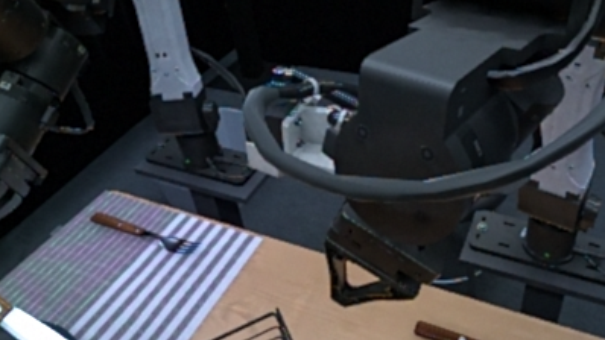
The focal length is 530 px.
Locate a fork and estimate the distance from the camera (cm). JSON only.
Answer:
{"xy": [104, 220], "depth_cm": 84.4}

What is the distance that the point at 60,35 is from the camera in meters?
0.462

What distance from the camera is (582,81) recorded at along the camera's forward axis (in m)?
0.446

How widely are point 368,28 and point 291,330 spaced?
171.0 cm

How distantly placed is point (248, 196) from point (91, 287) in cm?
24.1

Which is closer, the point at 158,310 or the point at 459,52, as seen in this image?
the point at 459,52

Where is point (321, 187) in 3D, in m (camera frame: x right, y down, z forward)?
(0.008, 0.006, 0.190)

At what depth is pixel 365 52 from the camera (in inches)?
87.85

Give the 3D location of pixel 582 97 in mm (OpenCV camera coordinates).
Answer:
(261, -66, 459)

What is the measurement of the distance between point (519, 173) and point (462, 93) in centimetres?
4.5

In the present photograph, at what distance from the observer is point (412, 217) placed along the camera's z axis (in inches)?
7.81

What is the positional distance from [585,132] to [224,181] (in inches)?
30.15

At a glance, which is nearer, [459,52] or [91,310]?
[459,52]

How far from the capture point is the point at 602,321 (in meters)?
1.287

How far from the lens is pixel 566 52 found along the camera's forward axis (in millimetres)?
193

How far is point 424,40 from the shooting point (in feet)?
0.661

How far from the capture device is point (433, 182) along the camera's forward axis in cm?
15.5
